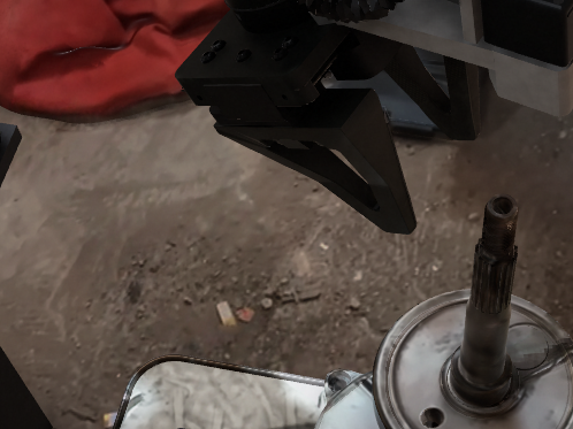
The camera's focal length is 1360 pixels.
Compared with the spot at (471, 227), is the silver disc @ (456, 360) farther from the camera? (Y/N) N
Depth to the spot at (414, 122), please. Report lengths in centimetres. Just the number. 106
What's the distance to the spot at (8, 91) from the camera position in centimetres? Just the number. 113
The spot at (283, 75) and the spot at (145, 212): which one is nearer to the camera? spot at (283, 75)
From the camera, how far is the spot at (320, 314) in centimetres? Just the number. 100
